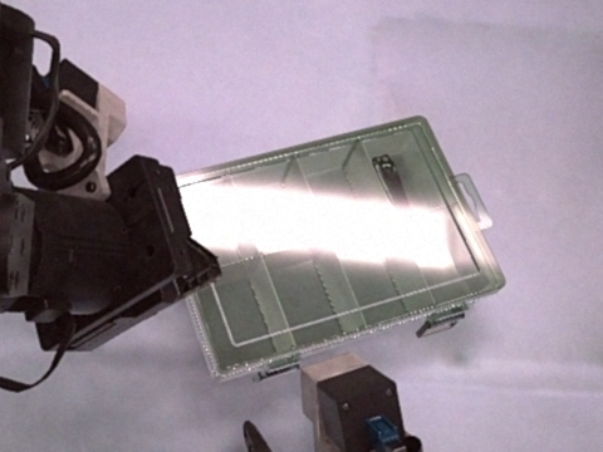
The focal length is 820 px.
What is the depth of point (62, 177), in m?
0.389
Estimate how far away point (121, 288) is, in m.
0.392
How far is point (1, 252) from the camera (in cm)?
25.8
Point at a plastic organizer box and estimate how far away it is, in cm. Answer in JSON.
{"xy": [333, 230], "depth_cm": 52.8}
